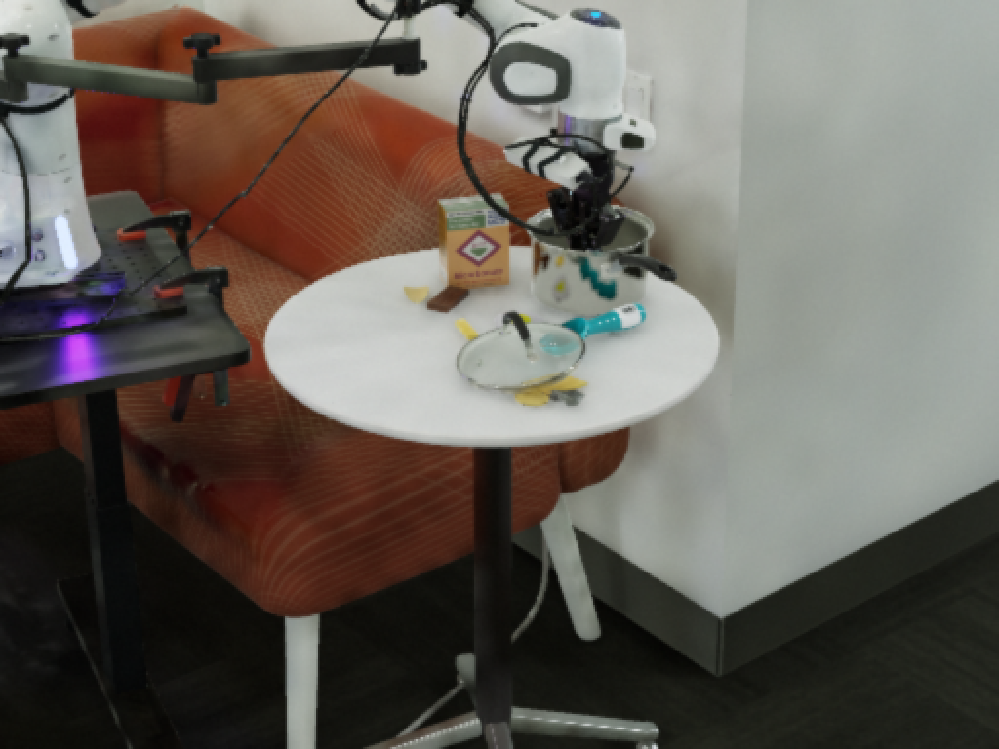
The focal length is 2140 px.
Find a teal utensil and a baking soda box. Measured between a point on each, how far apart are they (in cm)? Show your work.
Teal utensil: pixel (607, 324), depth ~ 283.6 cm
Baking soda box: pixel (471, 246), depth ~ 297.3 cm
Offset across the image ~ 21.4 cm
Depth offset = 297.3 - 283.6 = 13.7 cm
Straight-line distance = sqrt(offset across the image**2 + depth offset**2) = sqrt(21.4**2 + 13.7**2) = 25.4 cm
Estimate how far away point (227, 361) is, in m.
2.761
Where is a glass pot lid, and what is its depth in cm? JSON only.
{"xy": [490, 359], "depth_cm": 272.7}
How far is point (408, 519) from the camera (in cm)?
309.1
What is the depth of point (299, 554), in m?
3.003
